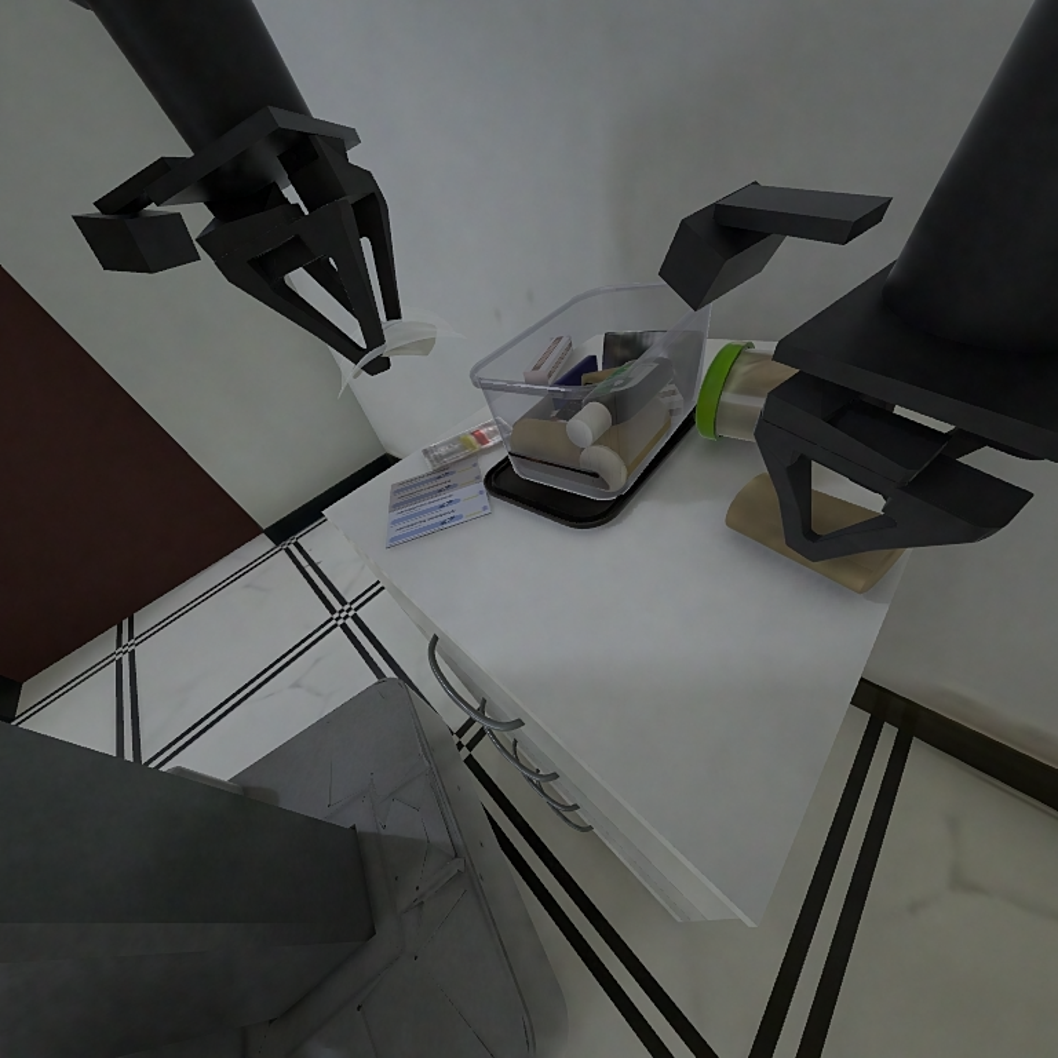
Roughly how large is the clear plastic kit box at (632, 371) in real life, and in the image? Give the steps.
Physical span ≈ 18.1 cm
Opposite edges: (508, 456), (709, 319)
Span in the image = sqrt((709 - 508)^2 + (456 - 319)^2) = 243 px
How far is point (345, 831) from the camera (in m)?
0.482
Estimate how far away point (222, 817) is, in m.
0.333
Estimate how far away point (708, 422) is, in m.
0.270
